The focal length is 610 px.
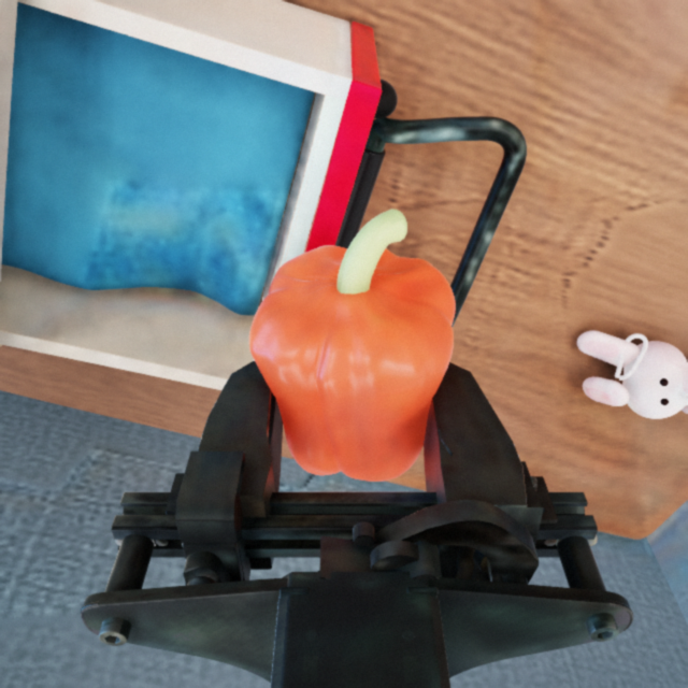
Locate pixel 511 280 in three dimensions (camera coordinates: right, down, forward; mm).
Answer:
(80, -31, 292)

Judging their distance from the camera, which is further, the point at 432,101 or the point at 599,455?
the point at 599,455

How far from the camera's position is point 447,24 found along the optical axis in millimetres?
227

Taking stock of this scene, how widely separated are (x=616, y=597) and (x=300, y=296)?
0.088 meters

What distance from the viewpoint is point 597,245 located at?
281 millimetres

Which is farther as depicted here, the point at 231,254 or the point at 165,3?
the point at 231,254

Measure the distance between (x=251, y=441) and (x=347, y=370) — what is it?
0.087 feet

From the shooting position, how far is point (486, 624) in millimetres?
115

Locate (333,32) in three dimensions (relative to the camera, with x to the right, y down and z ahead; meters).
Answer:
(-0.003, -0.103, 0.201)

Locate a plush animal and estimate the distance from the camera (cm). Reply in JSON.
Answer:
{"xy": [653, 372], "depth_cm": 29.5}

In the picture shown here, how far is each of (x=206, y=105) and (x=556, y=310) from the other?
0.193 m

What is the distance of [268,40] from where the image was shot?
6.51 inches

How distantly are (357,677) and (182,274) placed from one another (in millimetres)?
179

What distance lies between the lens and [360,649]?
99mm

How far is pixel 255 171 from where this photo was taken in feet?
0.671

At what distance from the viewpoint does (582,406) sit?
13.37 inches

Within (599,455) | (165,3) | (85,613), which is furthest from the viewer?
(599,455)

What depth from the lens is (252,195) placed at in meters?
0.210

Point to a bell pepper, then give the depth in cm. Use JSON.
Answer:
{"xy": [340, 380], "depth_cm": 13.0}
